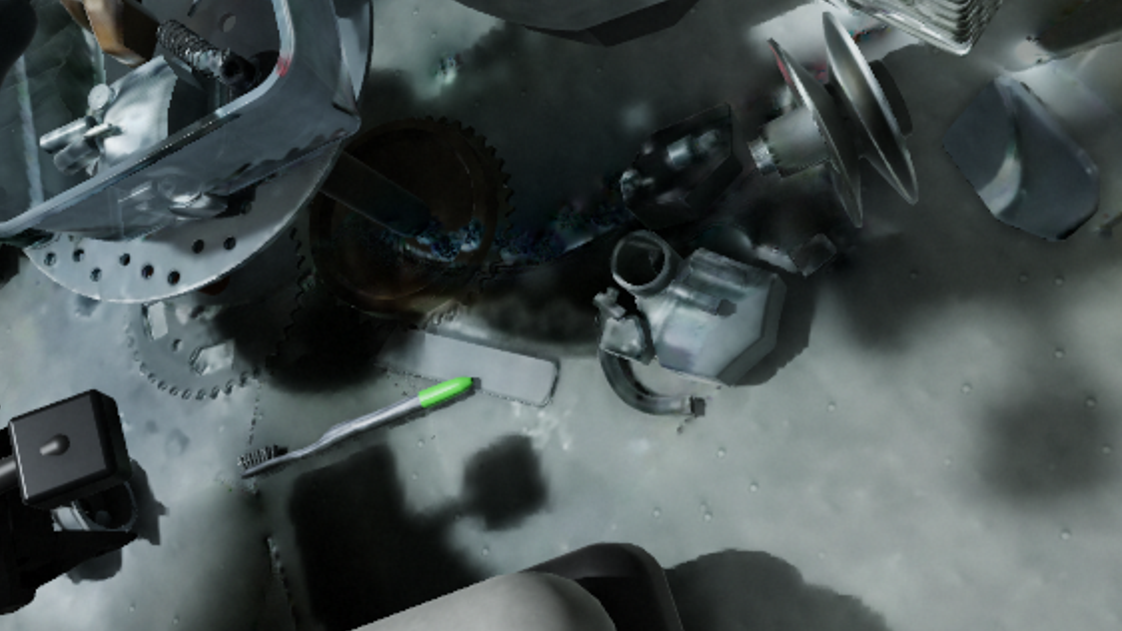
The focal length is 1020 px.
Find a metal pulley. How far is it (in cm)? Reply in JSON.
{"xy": [831, 134], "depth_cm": 50.2}
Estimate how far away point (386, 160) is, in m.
0.718
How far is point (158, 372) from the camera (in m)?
0.749
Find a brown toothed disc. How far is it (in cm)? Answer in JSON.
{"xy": [410, 228], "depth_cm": 68.0}
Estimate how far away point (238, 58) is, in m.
0.439
